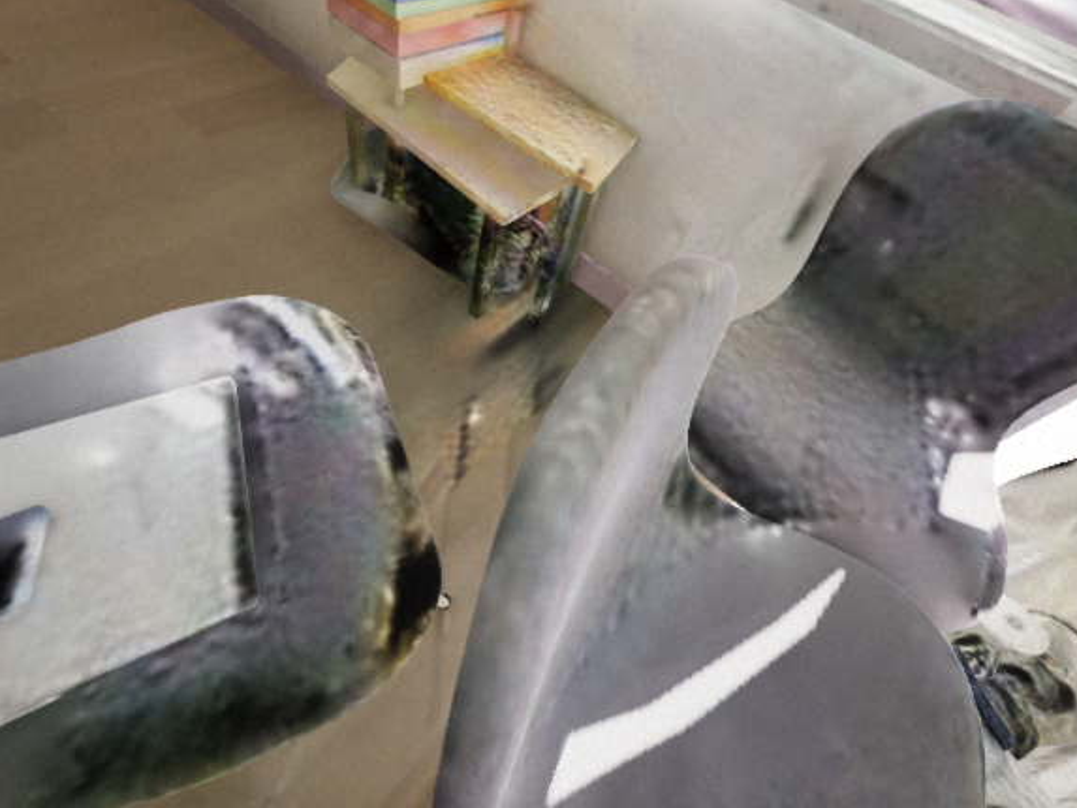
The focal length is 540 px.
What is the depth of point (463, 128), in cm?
119.4
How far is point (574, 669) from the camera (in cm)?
45.9
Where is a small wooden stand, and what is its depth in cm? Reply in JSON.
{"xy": [489, 139], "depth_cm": 119.2}
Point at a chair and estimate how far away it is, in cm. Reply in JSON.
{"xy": [891, 329], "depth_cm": 83.2}
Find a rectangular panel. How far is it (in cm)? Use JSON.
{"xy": [171, 577], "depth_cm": 44.8}
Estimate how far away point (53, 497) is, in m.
0.46
